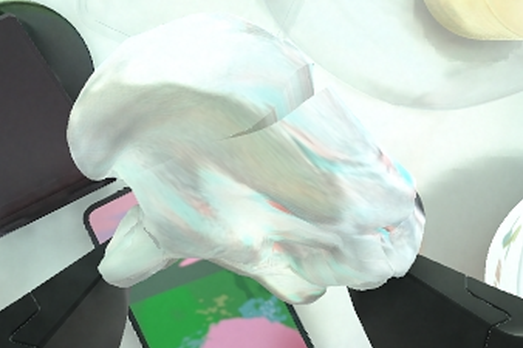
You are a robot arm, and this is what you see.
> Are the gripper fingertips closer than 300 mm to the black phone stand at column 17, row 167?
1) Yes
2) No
1
